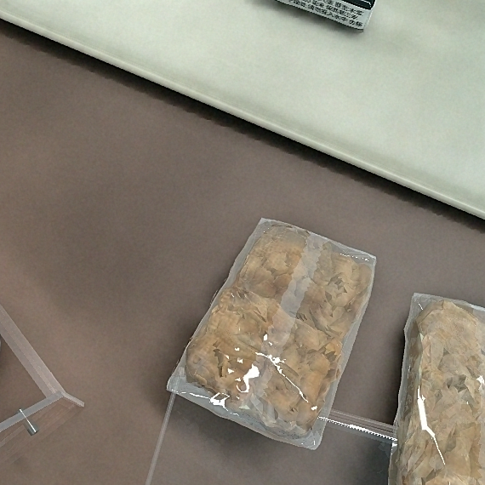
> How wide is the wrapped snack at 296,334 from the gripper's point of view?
6.6 cm.
